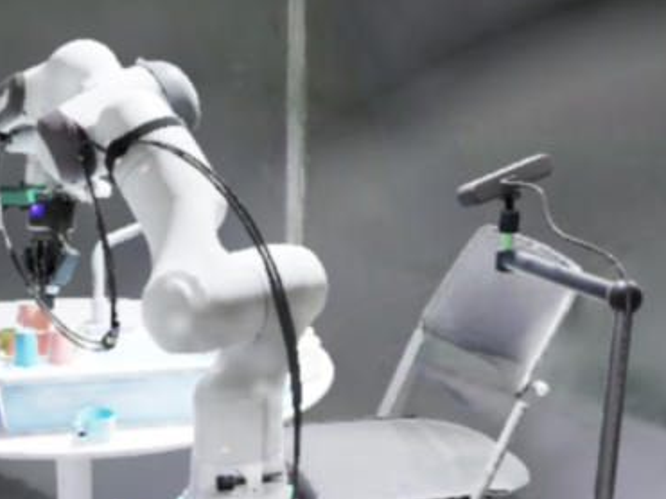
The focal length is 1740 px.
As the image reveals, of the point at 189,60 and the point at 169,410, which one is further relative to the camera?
the point at 189,60

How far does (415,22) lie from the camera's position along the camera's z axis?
3.91 metres

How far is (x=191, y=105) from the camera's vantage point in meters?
2.25

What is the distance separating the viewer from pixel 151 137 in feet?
6.93

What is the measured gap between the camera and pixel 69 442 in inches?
102.91

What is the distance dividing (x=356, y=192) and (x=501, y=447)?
0.95 meters

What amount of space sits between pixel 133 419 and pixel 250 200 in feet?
4.02

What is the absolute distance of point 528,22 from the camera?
13.167 feet

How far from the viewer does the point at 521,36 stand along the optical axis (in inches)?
158.05

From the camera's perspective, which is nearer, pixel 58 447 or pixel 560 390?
pixel 58 447

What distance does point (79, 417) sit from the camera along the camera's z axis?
259.8cm

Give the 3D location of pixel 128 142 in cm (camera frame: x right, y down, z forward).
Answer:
(-24.6, -12.9, 210.2)

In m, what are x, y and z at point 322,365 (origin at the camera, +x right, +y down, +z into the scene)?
(-0.018, 0.195, 2.942)

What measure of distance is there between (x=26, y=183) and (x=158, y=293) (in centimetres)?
70.4

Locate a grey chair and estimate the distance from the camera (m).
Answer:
(329, 480), 3.290 m

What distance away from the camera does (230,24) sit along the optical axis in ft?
12.30

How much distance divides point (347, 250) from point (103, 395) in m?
1.38
